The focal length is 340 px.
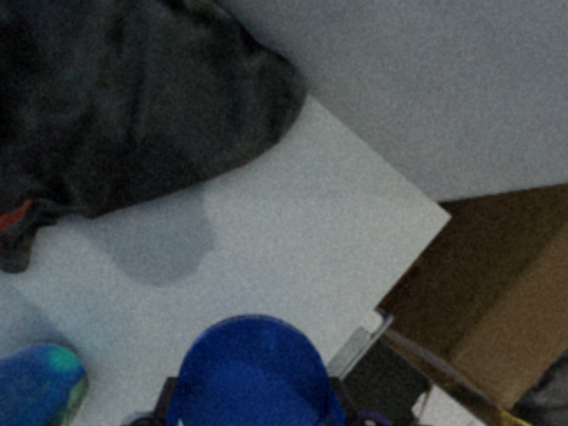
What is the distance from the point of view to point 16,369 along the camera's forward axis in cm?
18.2

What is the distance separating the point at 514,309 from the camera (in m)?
0.404

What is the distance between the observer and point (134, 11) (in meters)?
0.234

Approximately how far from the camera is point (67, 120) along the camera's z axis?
0.210 m

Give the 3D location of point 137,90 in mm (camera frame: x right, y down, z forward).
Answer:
(-106, -80, 238)

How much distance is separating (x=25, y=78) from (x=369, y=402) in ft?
3.924

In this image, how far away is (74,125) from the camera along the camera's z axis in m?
0.213

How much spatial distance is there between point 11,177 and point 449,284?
0.495 metres

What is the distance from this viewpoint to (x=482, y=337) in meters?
0.396

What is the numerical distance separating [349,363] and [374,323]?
0.064 m

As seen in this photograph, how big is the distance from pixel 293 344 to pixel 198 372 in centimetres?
5.0

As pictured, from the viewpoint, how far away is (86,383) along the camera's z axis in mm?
231

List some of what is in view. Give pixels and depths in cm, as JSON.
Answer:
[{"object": "blue lid", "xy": [232, 400], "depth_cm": 15.8}]

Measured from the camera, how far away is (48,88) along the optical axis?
209mm

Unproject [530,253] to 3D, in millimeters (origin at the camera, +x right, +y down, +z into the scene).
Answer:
(262, 54, 418)
